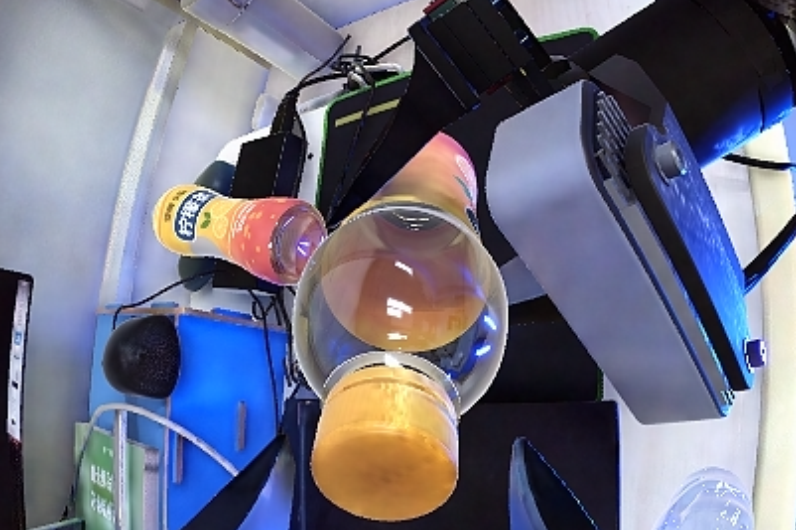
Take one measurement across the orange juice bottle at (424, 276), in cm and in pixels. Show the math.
Real size ≈ 5.5 cm
Opposite edges: (305, 266), (504, 283)
Size in pixels = √((504 - 305)² + (283 - 266)²) = 200 px
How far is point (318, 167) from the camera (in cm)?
47.7
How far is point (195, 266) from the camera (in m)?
0.515
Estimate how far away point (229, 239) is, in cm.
39.0
